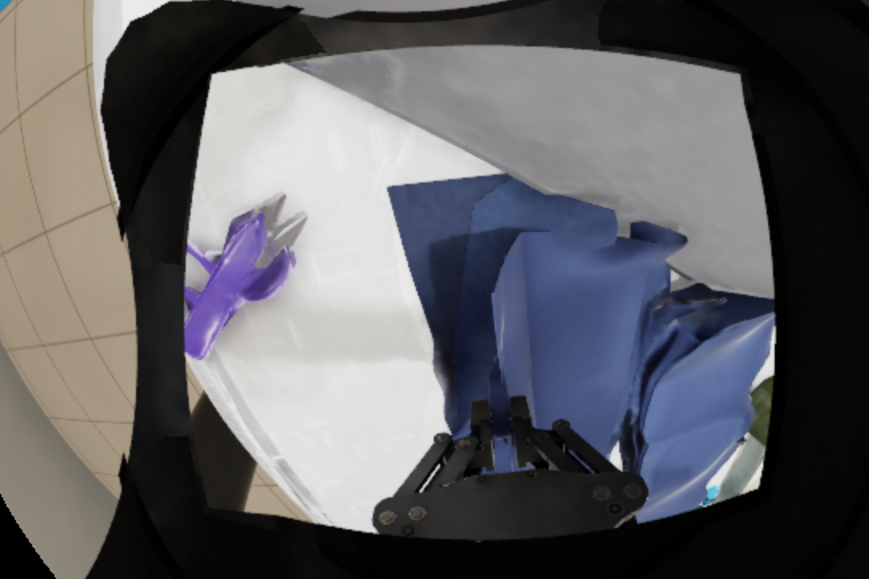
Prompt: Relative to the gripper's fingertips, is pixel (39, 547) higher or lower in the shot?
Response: lower

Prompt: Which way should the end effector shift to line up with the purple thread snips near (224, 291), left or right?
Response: left

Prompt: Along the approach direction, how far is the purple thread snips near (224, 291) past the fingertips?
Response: 0.3 in

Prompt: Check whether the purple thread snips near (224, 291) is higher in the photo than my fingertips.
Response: yes

